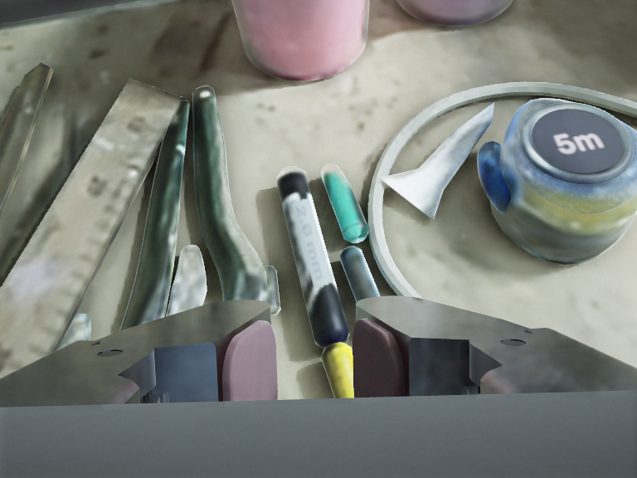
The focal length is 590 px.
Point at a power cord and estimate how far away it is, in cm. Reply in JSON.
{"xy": [582, 96], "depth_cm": 35.3}
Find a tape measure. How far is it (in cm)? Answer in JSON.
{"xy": [588, 190], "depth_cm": 27.7}
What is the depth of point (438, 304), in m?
0.163
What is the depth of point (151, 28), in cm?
42.6
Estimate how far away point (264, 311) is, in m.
0.162
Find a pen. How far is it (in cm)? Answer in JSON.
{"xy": [347, 217], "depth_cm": 30.5}
